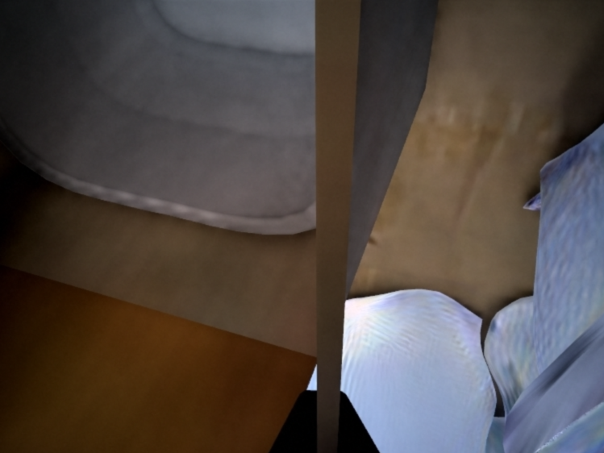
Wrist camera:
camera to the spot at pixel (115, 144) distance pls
28 cm
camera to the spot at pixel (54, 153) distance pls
27 cm
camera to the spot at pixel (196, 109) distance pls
29 cm
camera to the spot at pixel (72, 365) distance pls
20 cm
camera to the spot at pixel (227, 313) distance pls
22 cm
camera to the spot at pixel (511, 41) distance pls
31 cm
